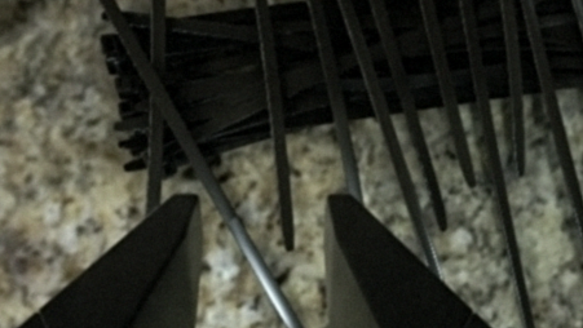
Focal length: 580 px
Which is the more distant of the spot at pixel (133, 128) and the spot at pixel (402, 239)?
The spot at pixel (402, 239), it's more distant.
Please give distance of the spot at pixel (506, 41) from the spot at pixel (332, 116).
Somewhere around 69 mm.
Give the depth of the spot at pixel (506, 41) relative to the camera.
About 216 mm.
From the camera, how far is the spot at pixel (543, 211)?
That's 233 mm.
